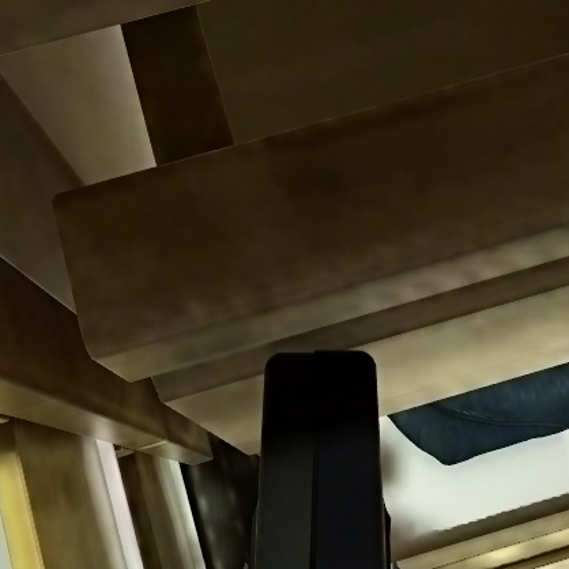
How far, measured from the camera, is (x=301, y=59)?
29.4 centimetres

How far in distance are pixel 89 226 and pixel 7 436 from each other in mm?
308

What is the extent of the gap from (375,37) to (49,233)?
0.551 ft

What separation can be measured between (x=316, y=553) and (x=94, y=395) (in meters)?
0.34

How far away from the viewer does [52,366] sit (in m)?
0.35

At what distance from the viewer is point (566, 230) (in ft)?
0.34

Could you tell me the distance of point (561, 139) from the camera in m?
0.10

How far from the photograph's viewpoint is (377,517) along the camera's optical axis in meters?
0.09

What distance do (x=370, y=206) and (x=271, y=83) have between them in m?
0.20

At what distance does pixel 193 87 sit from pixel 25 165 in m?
0.03

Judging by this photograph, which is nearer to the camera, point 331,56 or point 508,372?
point 508,372

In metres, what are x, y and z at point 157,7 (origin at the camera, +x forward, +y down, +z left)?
(0.100, -0.029, 0.013)

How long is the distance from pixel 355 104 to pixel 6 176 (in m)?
0.17

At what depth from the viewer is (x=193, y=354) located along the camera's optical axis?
4.38 inches

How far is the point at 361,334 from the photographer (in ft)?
0.46

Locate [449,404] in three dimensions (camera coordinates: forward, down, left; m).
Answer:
(0.708, 0.090, -0.124)

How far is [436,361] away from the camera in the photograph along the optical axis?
189mm

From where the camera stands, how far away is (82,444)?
1.618ft

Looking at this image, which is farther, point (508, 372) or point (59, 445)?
point (59, 445)

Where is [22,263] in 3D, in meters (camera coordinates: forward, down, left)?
(0.167, -0.004, 0.046)

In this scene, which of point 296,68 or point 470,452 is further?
point 470,452

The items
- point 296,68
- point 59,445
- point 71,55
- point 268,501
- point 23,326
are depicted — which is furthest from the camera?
point 59,445

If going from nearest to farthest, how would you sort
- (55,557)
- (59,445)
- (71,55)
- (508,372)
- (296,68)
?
1. (71,55)
2. (508,372)
3. (296,68)
4. (55,557)
5. (59,445)
